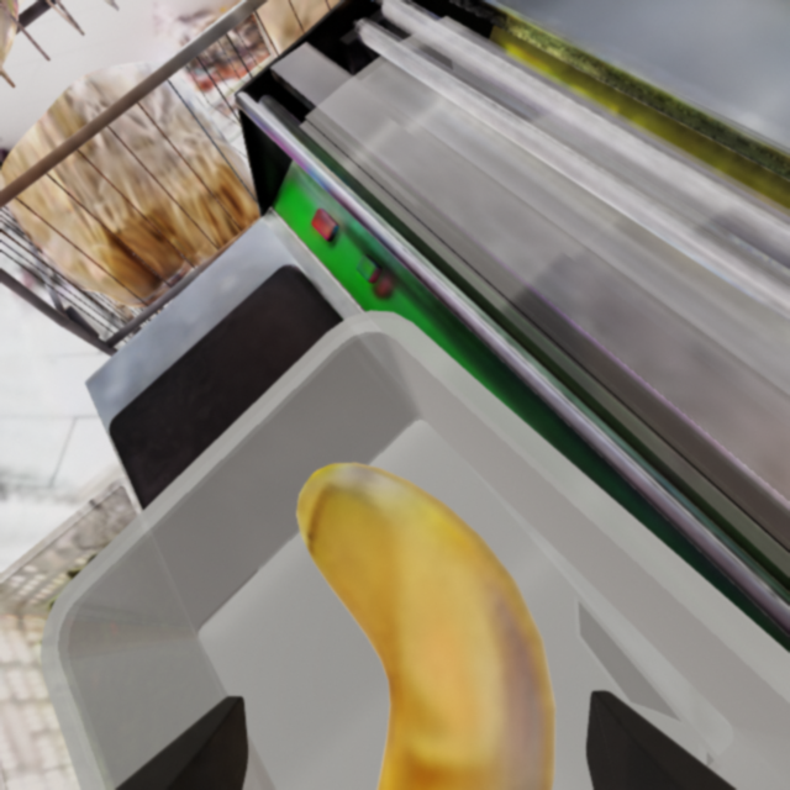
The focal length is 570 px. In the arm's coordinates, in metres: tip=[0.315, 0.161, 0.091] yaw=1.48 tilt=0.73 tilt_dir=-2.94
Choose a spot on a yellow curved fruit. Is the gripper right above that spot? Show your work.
Yellow curved fruit: pixel (428, 621)
Where the gripper would land: (469, 704)
Error right in the picture ≈ -0.011 m
Error up in the picture ≈ 0.021 m
Picture right, in the arm's axes = (cos(yaw), sin(yaw)) = (cos(1.48), sin(1.48)) = (0.091, 0.996)
Picture up, in the arm's axes = (-sin(yaw), cos(yaw)) = (-0.996, 0.091)
Move = error right * picture right + error up * picture up = -0.011 * (0.091, 0.996) + 0.021 * (-0.996, 0.091) = (-0.022, -0.009) m
Target = tip + move = (0.315, 0.161) + (-0.022, -0.009) = (0.293, 0.152) m
Length of the move = sqrt((-0.022)^2 + (-0.009)^2) = 0.024 m
Lined up (within 0.02 m)? 0.024 >= 0.02, so no
